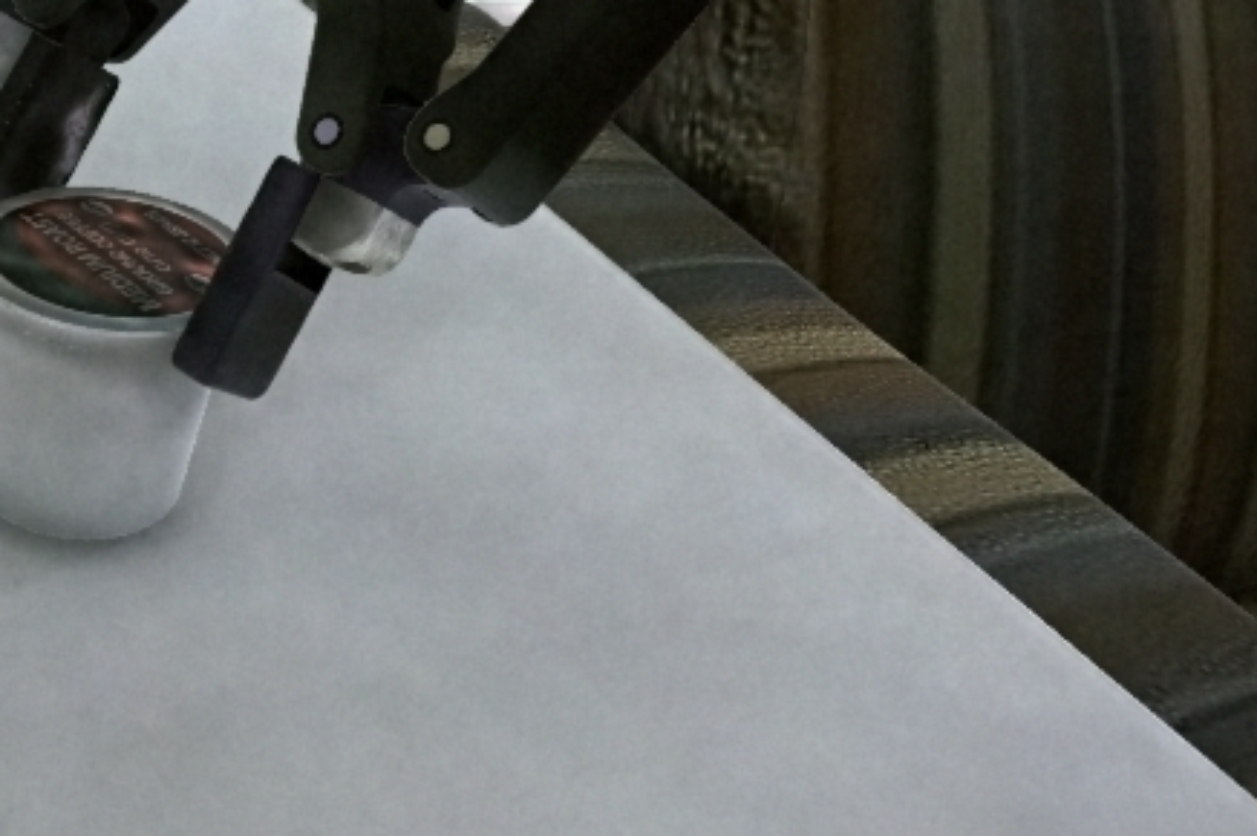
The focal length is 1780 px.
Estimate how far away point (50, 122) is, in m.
0.309
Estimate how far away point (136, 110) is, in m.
0.468
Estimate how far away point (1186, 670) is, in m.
0.423
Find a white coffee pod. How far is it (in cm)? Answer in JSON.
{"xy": [96, 373], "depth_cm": 28.3}
